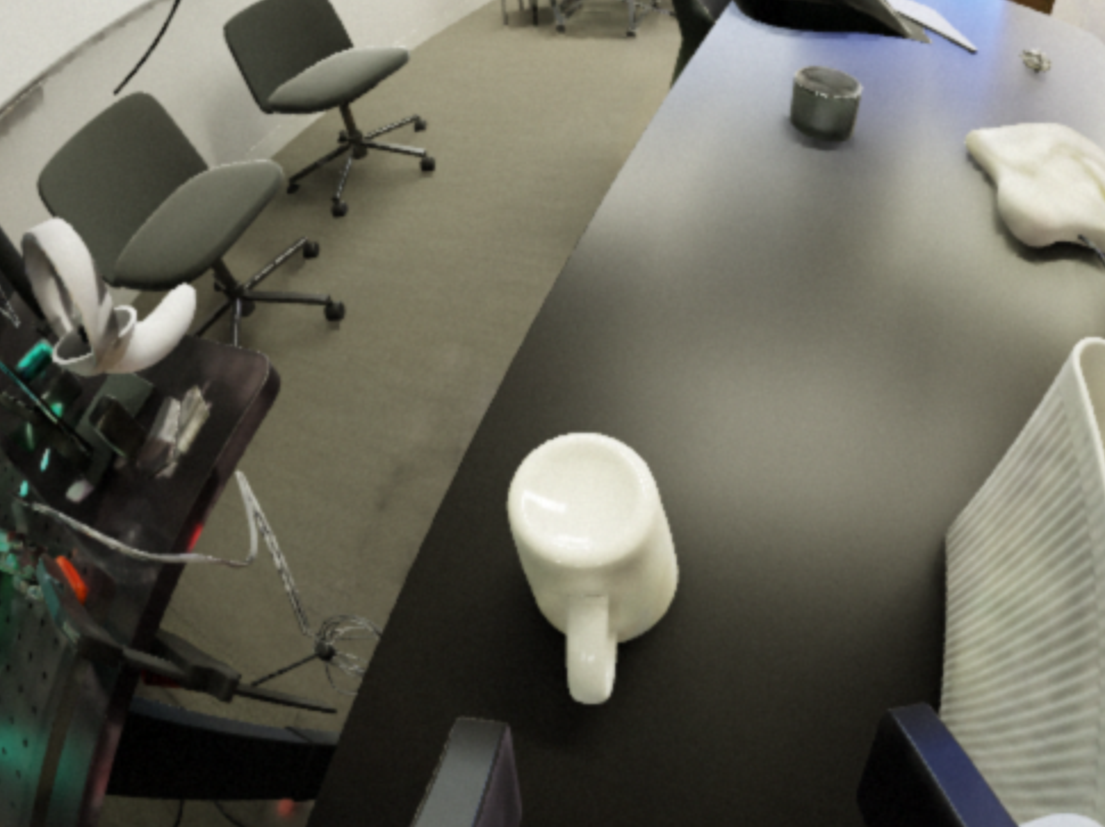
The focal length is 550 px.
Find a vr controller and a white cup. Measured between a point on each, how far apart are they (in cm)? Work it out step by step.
Vr controller: at (67, 299), depth ≈ 23.1 cm
White cup: at (591, 570), depth ≈ 19.4 cm
Difference in the image plane ≈ 38.7 cm
Depth difference = 23.1 − 19.4 = 3.7 cm
Distance = √(difference in the image plane² + depth difference²) = √(38.7² + 3.7²) = 38.9 cm
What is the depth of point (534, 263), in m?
1.533
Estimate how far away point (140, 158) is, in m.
1.048
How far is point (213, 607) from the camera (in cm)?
92.4
